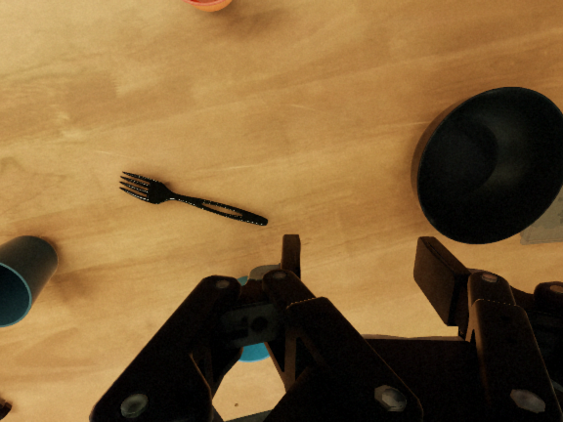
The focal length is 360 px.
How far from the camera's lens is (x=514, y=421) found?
64 millimetres

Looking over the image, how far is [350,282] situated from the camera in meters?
0.490

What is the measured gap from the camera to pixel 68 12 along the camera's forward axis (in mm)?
349

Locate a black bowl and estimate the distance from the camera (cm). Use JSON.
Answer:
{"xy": [473, 179], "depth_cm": 45.4}

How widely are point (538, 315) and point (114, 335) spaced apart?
491 millimetres

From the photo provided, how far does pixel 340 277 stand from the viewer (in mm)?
486

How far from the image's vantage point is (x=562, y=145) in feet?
1.284

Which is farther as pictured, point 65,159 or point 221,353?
point 65,159

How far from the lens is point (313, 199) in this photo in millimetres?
444

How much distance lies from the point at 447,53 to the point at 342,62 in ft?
0.392

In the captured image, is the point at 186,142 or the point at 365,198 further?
the point at 365,198

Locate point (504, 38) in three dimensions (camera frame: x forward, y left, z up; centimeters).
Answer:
(40.5, -25.0, 19.3)

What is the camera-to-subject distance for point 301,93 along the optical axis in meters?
0.400

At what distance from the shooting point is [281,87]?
0.395 metres

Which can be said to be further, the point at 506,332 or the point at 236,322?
the point at 236,322

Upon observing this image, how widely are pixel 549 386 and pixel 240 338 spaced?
3.13 inches

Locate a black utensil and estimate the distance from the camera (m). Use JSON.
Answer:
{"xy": [161, 193], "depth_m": 0.406}

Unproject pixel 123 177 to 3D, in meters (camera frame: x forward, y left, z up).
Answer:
(0.403, 0.178, 0.038)

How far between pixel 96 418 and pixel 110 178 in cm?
38.3
